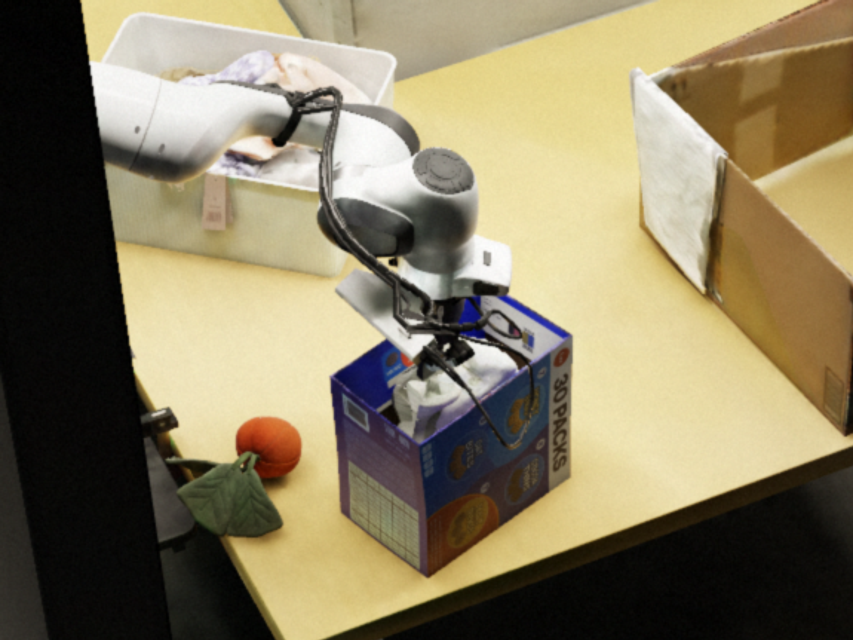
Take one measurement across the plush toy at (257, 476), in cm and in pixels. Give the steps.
True size ~ 15.9 cm
Endpoints: (188, 510), (300, 456)
Size in pixels = sqrt((300 - 188)**2 + (510 - 456)**2) = 124 px
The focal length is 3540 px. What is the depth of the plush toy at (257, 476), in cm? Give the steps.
Distance = focal length * true size / size in pixels = 3540 * 15.9 / 124 = 453.9 cm
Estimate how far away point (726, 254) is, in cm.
449.5
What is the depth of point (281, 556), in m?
4.292
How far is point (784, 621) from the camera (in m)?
5.188
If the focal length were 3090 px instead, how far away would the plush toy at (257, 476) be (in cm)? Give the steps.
Distance = focal length * true size / size in pixels = 3090 * 15.9 / 124 = 396.2 cm
